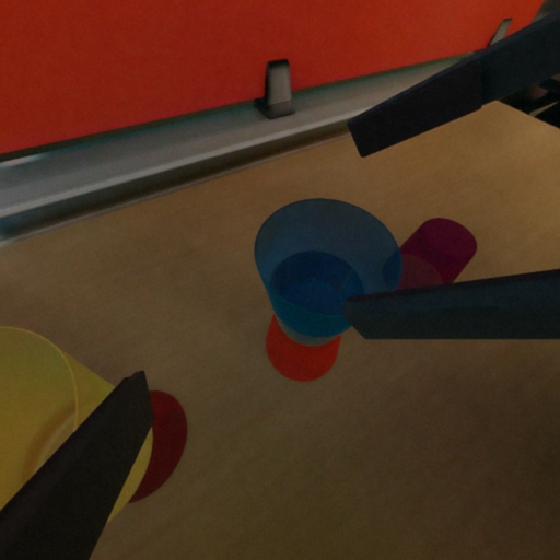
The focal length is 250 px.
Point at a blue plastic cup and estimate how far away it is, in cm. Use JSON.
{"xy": [326, 246], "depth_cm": 18.2}
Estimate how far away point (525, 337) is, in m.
0.060
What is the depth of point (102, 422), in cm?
6.7
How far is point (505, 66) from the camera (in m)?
0.100
